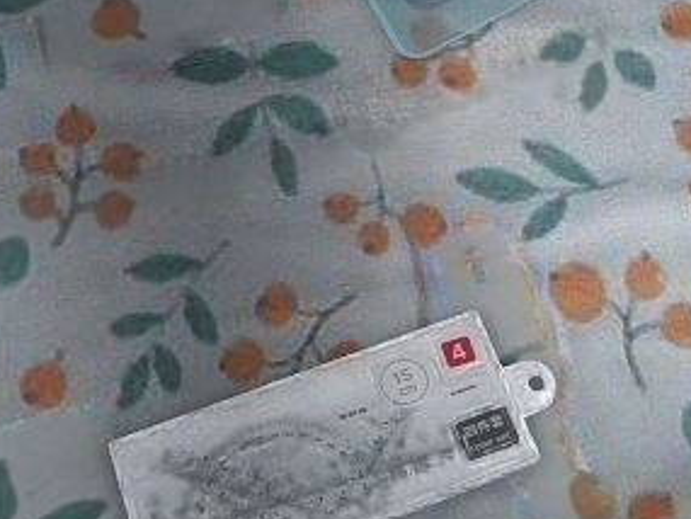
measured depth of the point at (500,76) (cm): 68.1
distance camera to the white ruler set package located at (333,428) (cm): 61.6
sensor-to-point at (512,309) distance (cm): 63.9
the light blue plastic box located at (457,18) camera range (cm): 67.3
